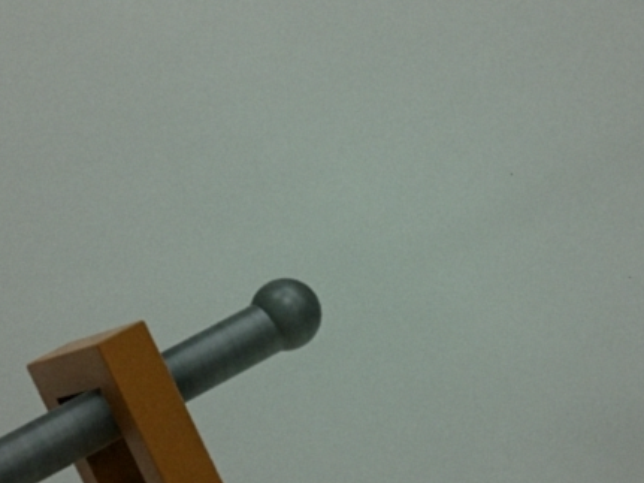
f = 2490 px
In the depth comparison of point x=581, y=431 and point x=257, y=296, the closer one is point x=257, y=296.
Looking through the camera, point x=289, y=130 is about forty-nine centimetres away.
From the viewpoint of this photo, point x=256, y=74 is fifty centimetres away.
